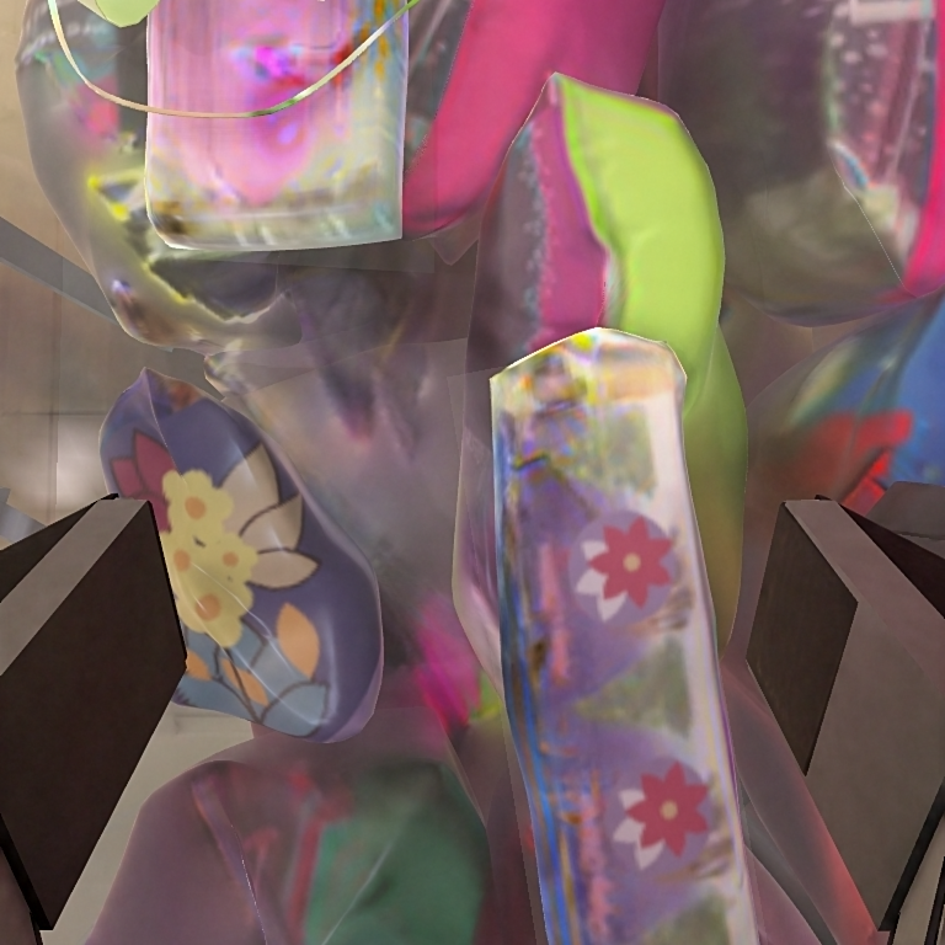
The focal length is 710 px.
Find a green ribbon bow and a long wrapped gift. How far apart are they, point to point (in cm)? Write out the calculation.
Green ribbon bow: at (405, 9), depth ~ 16.3 cm
Long wrapped gift: at (603, 820), depth ~ 16.4 cm
Offset across the image ~ 19.2 cm
Depth offset = 16.4 - 16.3 = 0.1 cm
Total distance = sqrt(offset across the image**2 + depth offset**2) = sqrt(19.2**2 + 0.1**2) = 19.2 cm
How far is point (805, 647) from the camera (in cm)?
8.2
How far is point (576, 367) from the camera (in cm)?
17.1
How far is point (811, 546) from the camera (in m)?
0.08
